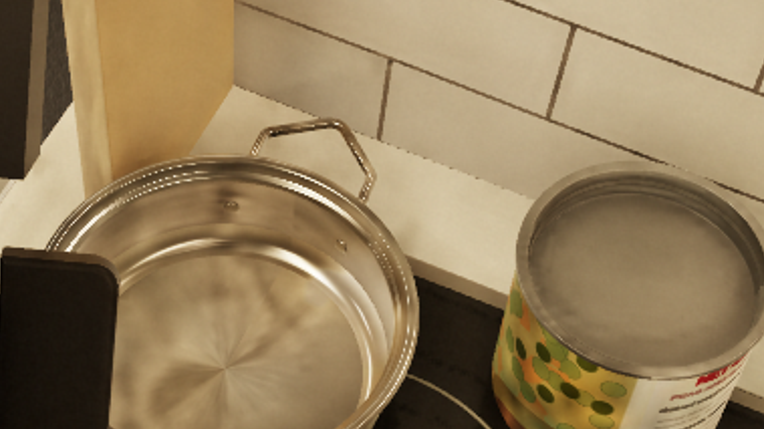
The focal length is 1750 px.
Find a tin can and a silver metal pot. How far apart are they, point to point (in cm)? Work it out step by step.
Tin can: pixel (613, 365), depth: about 41.6 cm
Silver metal pot: pixel (242, 252), depth: about 49.2 cm
Gap across the image: about 9.9 cm
Depth gap = 49.2 - 41.6 = 7.6 cm
Total distance = sqrt(gap across the image^2 + depth gap^2) = sqrt(9.9^2 + 7.6^2) = 12.5 cm
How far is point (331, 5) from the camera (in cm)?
48.5
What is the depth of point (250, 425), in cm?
46.4
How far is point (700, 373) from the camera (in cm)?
41.7
